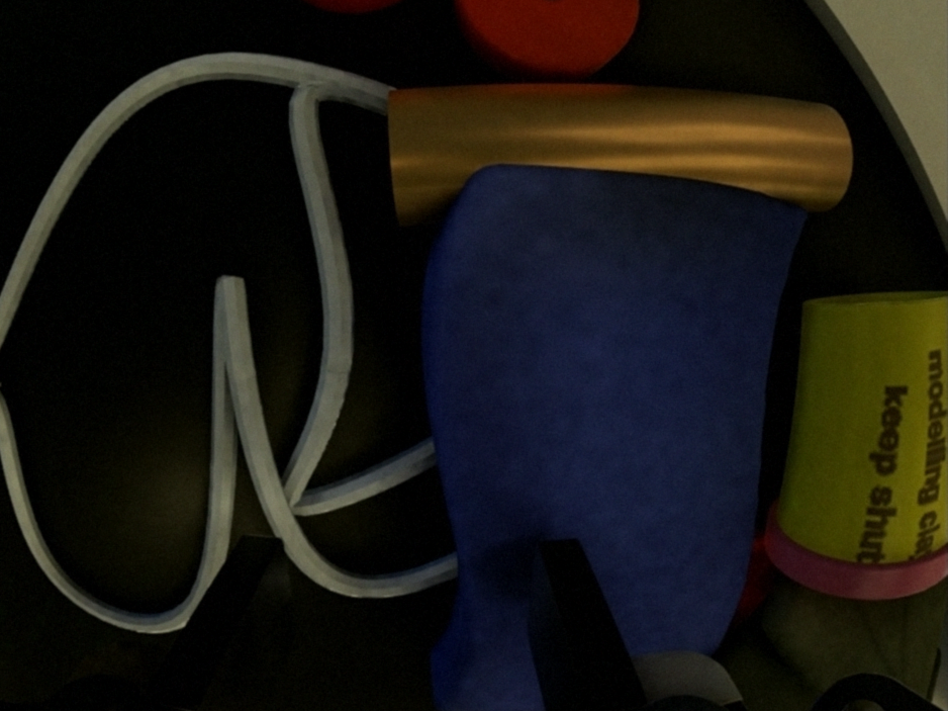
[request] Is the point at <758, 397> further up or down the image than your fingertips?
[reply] Up.
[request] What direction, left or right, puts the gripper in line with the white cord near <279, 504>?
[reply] Left.
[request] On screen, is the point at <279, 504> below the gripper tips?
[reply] No.
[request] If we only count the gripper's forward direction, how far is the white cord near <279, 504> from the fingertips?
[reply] 18 millimetres.
